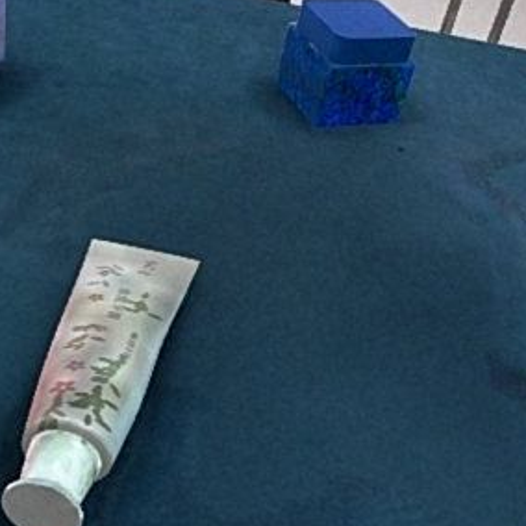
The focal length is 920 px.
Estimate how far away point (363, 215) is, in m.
0.524
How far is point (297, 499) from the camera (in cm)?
35.8
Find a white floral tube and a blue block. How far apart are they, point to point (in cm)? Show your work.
White floral tube: pixel (91, 339), depth ≈ 37.5 cm
Blue block: pixel (343, 78), depth ≈ 57.8 cm
Offset across the image ≈ 19.8 cm
Depth offset = 57.8 - 37.5 = 20.3 cm
Total distance = √(offset across the image² + depth offset²) = √(19.8² + 20.3²) = 28.4 cm
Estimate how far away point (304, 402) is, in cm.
40.0
